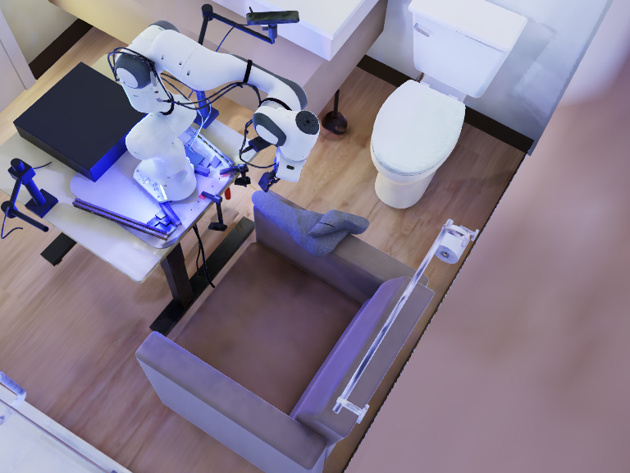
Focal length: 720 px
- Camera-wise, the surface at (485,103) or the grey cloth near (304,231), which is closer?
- In this photo, of the surface at (485,103) and the grey cloth near (304,231), the one closer to the camera is the grey cloth near (304,231).
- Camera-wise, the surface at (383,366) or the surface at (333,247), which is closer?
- In this photo, of the surface at (383,366) and the surface at (333,247), the one closer to the camera is the surface at (383,366).
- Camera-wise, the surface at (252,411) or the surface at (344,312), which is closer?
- In this photo, of the surface at (252,411) and the surface at (344,312), the one closer to the camera is the surface at (252,411).
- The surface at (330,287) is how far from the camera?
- Seen from the camera, the surface at (330,287) lies at a depth of 9ft.
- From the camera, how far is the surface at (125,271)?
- The camera depth at the surface at (125,271) is 8ft.
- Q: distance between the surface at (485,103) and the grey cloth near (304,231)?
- A string stretched from the surface at (485,103) to the grey cloth near (304,231) would measure 5ft.
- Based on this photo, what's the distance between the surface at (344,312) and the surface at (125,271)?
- The straight-line distance between the surface at (344,312) and the surface at (125,271) is 3ft.
